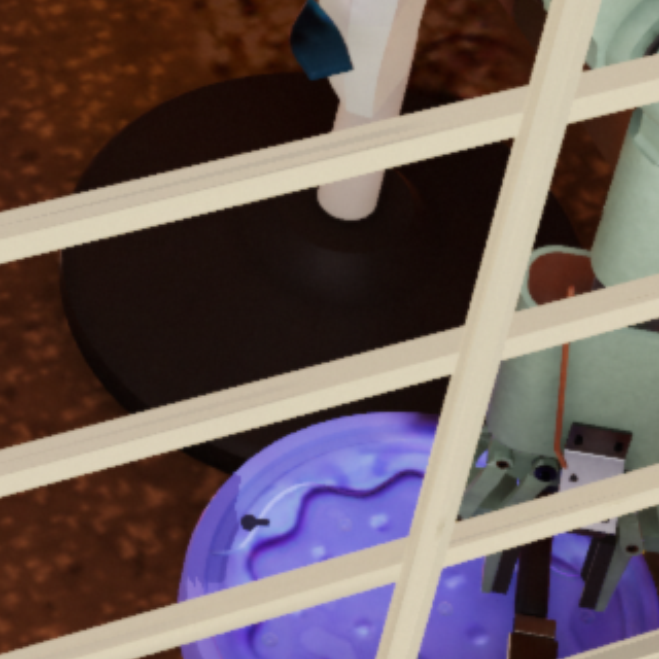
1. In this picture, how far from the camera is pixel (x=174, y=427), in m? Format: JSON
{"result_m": 1.11}
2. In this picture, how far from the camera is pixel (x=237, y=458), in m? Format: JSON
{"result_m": 2.11}
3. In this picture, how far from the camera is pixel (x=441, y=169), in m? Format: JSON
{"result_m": 2.24}
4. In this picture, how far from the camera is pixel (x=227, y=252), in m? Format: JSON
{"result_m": 2.16}
